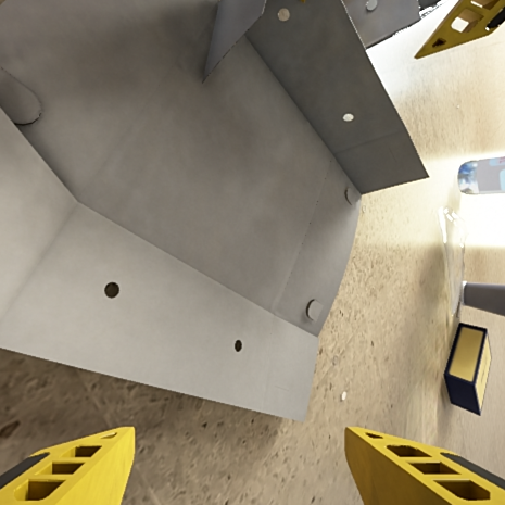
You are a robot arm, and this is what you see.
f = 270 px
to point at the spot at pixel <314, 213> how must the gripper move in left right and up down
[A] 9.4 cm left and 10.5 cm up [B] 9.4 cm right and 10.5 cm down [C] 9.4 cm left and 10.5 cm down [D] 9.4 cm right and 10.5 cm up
D
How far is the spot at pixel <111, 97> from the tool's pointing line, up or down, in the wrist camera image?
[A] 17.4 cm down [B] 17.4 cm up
B
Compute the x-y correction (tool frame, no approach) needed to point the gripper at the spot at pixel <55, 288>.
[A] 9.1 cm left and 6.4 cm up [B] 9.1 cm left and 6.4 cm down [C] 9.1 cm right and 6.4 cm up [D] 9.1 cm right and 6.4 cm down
A
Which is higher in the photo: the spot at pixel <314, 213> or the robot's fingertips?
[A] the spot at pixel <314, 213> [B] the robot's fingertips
A
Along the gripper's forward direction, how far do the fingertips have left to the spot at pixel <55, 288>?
1.4 cm
